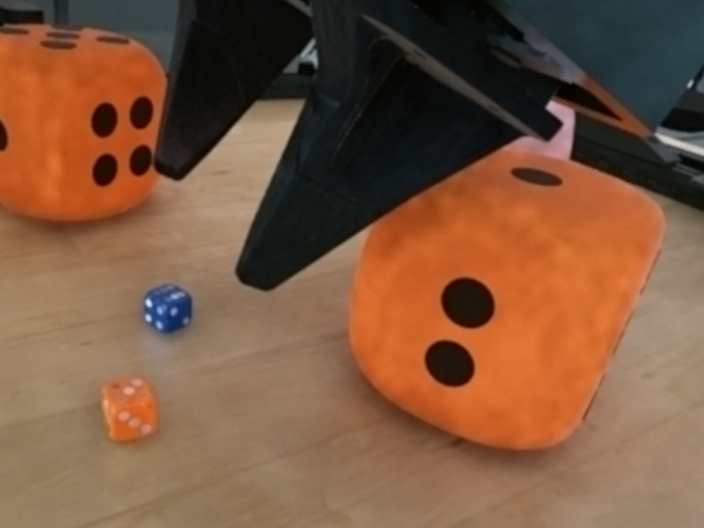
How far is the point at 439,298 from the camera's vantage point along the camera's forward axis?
21.0 cm

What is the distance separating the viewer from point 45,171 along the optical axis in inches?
11.74

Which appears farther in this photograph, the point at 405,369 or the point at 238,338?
the point at 238,338

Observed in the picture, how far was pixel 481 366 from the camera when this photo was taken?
0.211 meters

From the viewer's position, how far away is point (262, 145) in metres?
0.490

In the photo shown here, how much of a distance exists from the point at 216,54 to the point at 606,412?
7.42 inches

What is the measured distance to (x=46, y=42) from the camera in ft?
0.990

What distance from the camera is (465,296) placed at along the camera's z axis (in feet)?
0.675

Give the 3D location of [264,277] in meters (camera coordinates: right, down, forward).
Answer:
(-0.022, 0.003, 0.171)

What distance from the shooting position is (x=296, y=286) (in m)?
0.306

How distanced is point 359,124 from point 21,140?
211mm

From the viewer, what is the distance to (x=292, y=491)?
192 millimetres

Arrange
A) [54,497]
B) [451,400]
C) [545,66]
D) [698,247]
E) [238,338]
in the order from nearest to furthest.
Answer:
[545,66] < [54,497] < [451,400] < [238,338] < [698,247]

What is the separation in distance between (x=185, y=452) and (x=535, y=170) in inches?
5.69

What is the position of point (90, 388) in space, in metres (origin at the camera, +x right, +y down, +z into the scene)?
(-0.087, 0.042, 0.216)

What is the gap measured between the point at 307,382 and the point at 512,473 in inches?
2.94

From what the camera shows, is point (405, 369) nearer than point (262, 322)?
Yes
